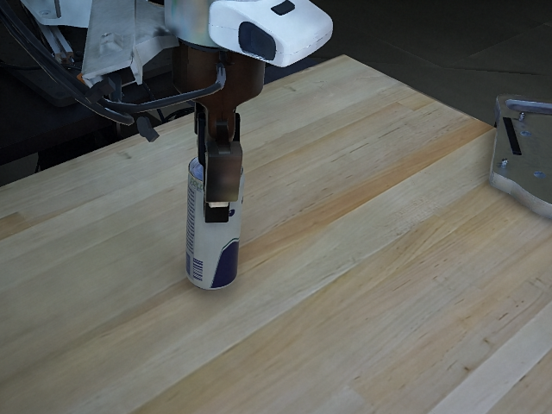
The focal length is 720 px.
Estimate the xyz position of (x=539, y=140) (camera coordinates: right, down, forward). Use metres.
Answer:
(0.353, -0.090, 0.968)

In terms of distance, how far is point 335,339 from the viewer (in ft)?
2.249

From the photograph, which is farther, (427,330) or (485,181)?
(485,181)

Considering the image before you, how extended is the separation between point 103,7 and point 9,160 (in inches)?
14.65

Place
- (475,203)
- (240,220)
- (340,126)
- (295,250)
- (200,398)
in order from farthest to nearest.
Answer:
(340,126)
(475,203)
(295,250)
(240,220)
(200,398)

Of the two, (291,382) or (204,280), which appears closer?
(291,382)

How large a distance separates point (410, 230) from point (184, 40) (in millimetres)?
388

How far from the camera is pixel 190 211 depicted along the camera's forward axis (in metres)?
0.667

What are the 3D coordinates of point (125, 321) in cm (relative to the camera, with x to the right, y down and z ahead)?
(-14.3, 10.9, 68.7)

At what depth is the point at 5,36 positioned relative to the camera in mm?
1080

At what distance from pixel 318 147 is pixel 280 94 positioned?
5.85 inches

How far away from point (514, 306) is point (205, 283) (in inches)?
12.41

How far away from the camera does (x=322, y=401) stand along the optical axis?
24.67 inches

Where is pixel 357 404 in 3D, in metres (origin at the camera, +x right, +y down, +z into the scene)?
(0.071, 0.172, 0.626)

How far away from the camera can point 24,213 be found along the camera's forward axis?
0.806 m

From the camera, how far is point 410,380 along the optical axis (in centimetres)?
65.1

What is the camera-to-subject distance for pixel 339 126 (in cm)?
100.4

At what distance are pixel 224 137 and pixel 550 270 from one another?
1.380 ft

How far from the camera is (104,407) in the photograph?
607mm

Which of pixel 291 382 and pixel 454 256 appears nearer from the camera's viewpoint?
pixel 291 382

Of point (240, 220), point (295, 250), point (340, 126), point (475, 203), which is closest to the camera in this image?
point (240, 220)

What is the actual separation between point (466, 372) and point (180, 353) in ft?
0.862

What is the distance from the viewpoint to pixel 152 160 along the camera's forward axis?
2.973 ft
